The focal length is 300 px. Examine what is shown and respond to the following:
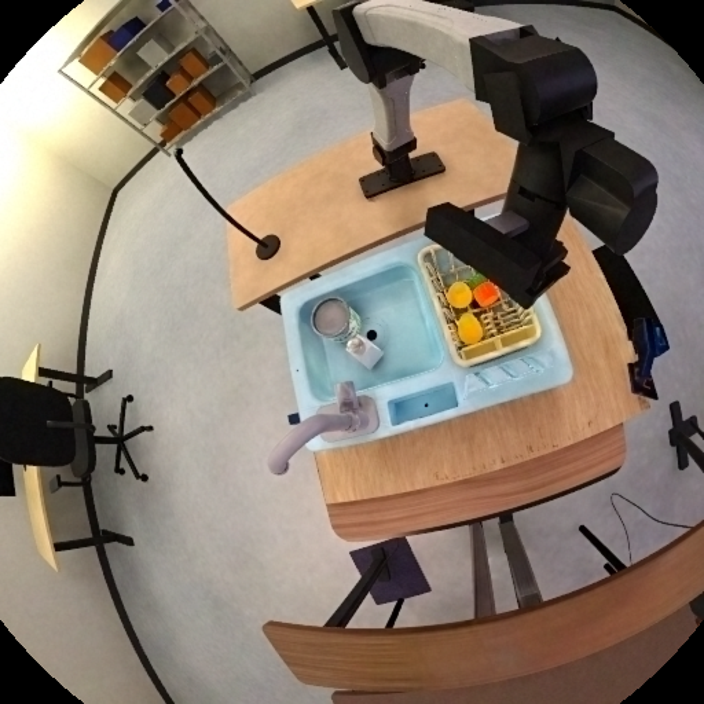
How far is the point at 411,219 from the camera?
59.3cm

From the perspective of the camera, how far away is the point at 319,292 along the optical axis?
0.481 meters

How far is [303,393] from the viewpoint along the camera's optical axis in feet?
1.491

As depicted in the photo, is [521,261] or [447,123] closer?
[521,261]

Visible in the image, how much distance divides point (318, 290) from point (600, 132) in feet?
1.406

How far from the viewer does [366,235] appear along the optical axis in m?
0.623

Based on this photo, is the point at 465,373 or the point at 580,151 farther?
the point at 465,373

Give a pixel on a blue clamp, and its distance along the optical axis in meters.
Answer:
[649,345], 0.290 meters

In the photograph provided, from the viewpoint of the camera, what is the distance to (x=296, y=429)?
0.894 feet

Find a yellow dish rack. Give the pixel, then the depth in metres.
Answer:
(508, 338), 0.396 metres

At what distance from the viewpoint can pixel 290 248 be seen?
690 millimetres

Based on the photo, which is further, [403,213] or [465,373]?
[403,213]

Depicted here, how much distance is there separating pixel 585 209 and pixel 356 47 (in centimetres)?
29.5

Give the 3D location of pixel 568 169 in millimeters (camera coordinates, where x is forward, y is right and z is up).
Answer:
(139, 142, 119)

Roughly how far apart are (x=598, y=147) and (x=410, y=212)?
51.2cm

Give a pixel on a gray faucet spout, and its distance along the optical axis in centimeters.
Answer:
(293, 446), 26.8 centimeters

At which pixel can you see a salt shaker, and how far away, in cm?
(354,347), 41.6 cm

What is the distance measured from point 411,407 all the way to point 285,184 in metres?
0.690

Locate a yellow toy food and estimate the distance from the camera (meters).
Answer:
[470,323], 0.376 meters

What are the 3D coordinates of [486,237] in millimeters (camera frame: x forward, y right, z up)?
(187, 93, 79)

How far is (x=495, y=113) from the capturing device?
0.150 metres

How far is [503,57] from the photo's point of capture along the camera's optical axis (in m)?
0.106

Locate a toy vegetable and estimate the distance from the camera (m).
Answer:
[483,288], 0.401 m
